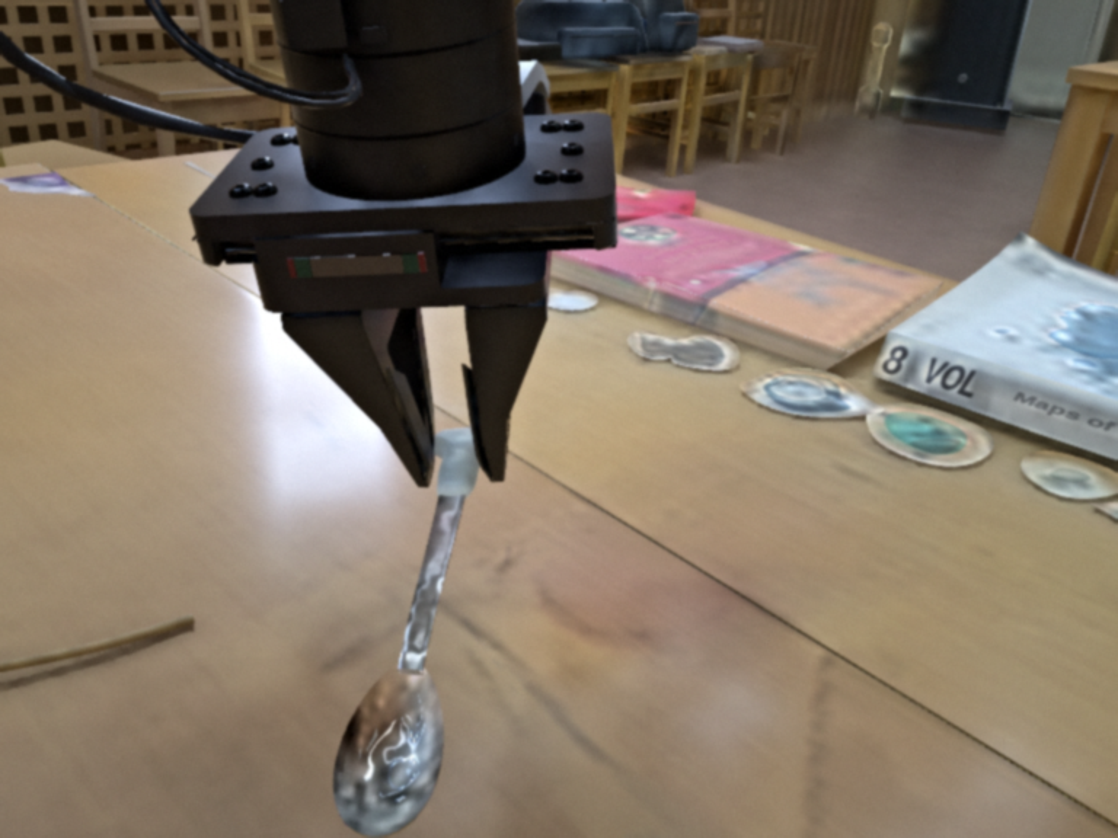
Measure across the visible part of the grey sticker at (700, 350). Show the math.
Actual size ≈ 6.5 cm
Edges: (630, 347), (739, 353)
Size in pixels = √((739 - 630)² + (353 - 347)²) = 109 px
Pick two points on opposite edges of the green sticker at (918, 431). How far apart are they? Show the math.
Actual size ≈ 6.3 cm
Edges: (866, 414), (988, 455)
Size in pixels = √((988 - 866)² + (455 - 414)²) = 129 px
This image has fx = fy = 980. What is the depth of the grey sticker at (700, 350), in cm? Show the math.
Distance from the camera = focal length · actual size / size in pixels = 980 · 6.5 / 109 = 58.4 cm
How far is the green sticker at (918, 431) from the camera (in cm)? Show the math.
Distance from the camera = focal length · actual size / size in pixels = 980 · 6.3 / 129 = 47.9 cm
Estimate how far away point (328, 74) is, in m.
0.22
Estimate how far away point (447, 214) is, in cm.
22.9
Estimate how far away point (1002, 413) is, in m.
0.52
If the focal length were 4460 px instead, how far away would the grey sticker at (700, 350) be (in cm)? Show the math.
Distance from the camera = focal length · actual size / size in pixels = 4460 · 6.5 / 109 = 266.0 cm
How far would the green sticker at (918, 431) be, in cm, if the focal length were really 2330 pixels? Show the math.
Distance from the camera = focal length · actual size / size in pixels = 2330 · 6.3 / 129 = 113.8 cm
